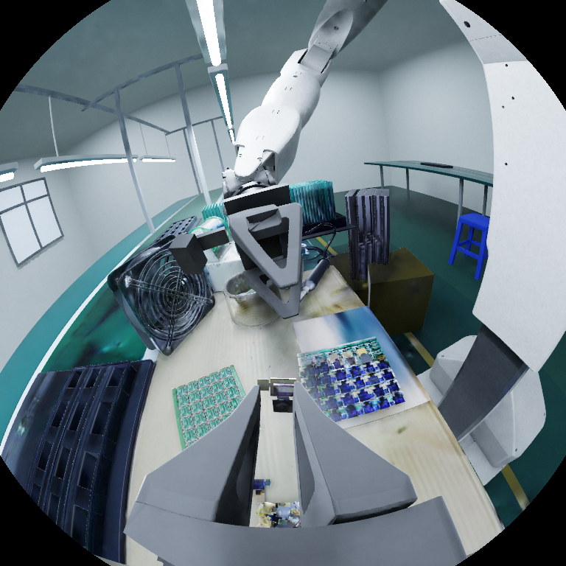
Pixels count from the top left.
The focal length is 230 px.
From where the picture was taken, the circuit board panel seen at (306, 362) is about 29 centimeters away.
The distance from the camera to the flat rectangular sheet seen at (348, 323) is 34 centimeters.
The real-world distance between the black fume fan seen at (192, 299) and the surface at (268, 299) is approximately 23 centimeters.
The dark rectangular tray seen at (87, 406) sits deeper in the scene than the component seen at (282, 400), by 11 centimeters.
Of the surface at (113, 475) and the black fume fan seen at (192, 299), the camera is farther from the black fume fan seen at (192, 299).
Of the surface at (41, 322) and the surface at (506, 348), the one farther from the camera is the surface at (41, 322).
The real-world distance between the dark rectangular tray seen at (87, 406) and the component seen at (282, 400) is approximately 34 centimeters.
